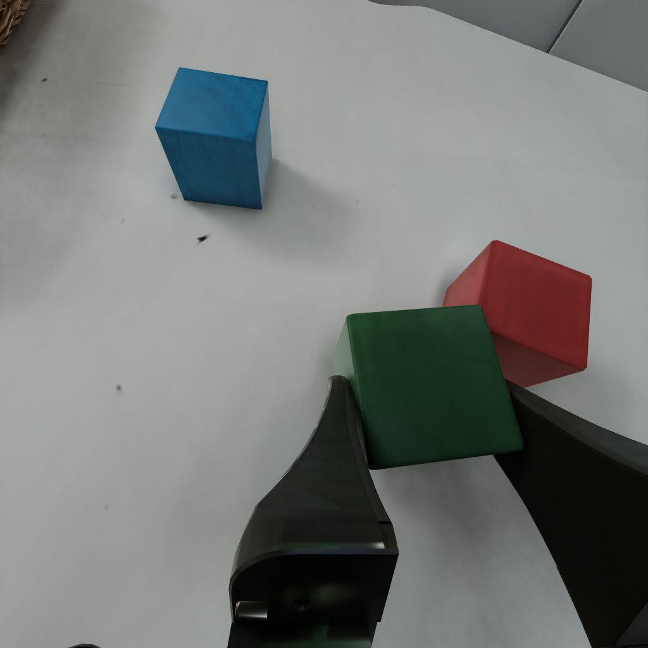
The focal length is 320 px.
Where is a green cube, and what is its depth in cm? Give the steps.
Location: (424, 358)
Opposite edges: (416, 308), (436, 461)
Size in the image = sqrt((436 - 416)**2 + (461 - 308)**2) = 154 px
True size ~ 4.9 cm
Distance from the camera = focal length * true size / size in the image = 320 * 4.9 / 154 = 10.2 cm
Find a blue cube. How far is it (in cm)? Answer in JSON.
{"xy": [195, 121], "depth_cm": 16.1}
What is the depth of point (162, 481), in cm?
14.3
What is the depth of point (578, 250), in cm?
22.0
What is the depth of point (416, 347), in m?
0.106
